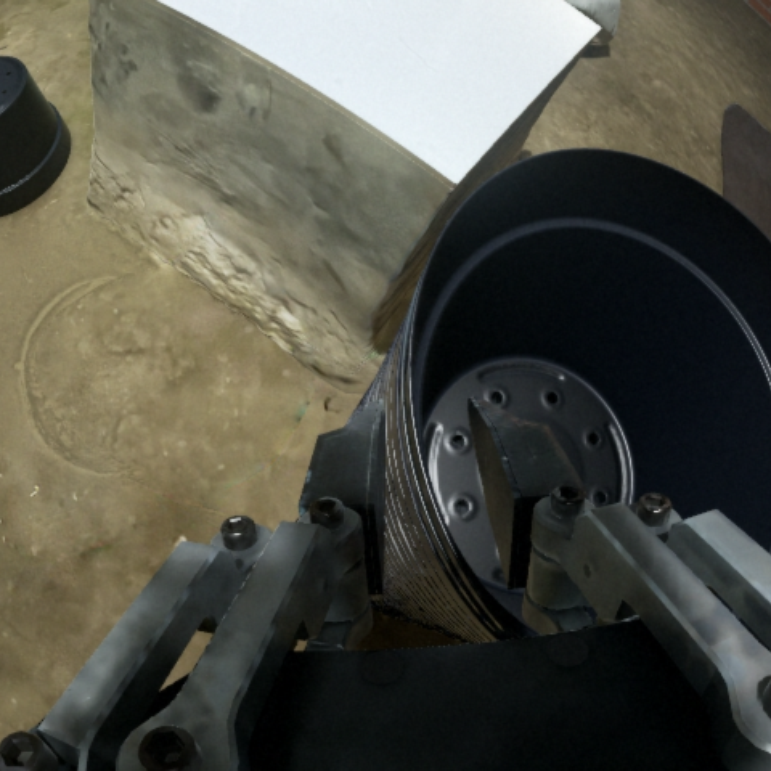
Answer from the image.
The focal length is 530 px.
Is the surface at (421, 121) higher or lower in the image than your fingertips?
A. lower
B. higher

B

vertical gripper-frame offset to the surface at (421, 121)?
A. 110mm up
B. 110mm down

A

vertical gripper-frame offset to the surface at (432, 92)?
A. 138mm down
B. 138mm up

B

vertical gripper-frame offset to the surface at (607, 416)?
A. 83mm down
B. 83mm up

A

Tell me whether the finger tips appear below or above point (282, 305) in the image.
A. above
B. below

B

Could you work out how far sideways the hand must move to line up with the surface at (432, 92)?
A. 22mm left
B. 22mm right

B

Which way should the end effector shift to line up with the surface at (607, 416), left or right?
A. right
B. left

A

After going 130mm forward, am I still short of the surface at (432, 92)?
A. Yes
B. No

A

